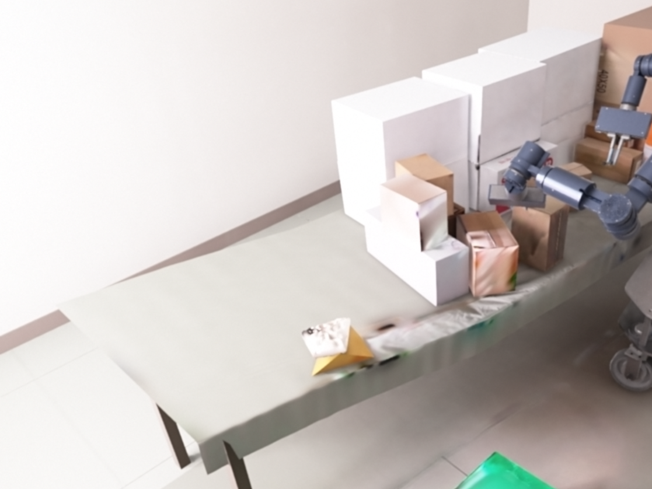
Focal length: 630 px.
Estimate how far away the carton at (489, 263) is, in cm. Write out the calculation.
Actual size ≈ 28.2 cm
Opposite edges: (483, 211), (494, 294)
Size in the image = √((494 - 483)² + (294 - 211)²) = 84 px
Depth = focal length · actual size / size in the image = 630 · 28.2 / 84 = 211.5 cm
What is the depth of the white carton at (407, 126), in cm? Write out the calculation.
Actual size ≈ 48.6 cm
Opposite edges: (336, 147), (468, 109)
Size in the image = √((468 - 336)² + (147 - 109)²) = 137 px
Depth = focal length · actual size / size in the image = 630 · 48.6 / 137 = 223.5 cm
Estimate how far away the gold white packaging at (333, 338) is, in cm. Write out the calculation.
Actual size ≈ 12.7 cm
Opposite edges: (329, 322), (342, 366)
Size in the image = √((342 - 329)² + (366 - 322)²) = 46 px
Depth = focal length · actual size / size in the image = 630 · 12.7 / 46 = 173.9 cm
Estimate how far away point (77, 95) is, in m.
2.565
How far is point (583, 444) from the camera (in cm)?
211.6
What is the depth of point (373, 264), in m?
2.166
